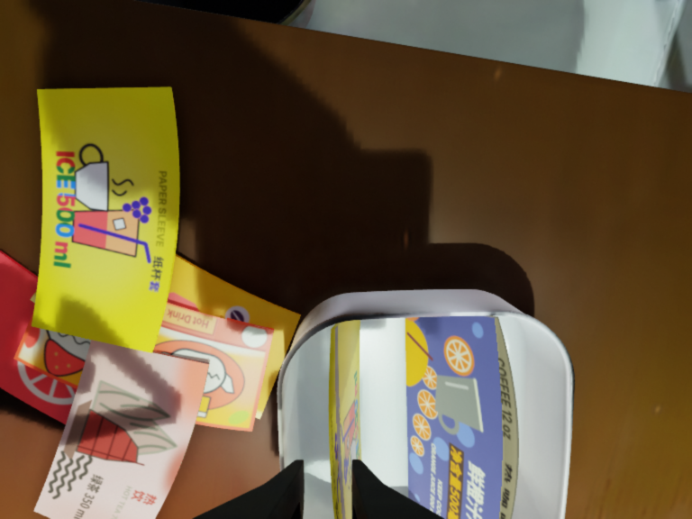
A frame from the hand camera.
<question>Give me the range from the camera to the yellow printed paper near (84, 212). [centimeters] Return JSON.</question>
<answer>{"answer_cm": 24.3}</answer>
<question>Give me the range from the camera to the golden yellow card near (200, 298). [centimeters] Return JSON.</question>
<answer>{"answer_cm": 25.7}</answer>
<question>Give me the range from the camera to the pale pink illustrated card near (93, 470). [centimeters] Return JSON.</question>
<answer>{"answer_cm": 27.1}</answer>
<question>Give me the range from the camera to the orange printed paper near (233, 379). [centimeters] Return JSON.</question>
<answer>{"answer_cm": 26.4}</answer>
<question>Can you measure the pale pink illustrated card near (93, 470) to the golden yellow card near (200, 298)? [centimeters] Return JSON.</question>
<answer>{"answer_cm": 10.6}</answer>
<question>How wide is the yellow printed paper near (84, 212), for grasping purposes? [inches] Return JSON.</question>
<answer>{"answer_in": 2.4}</answer>
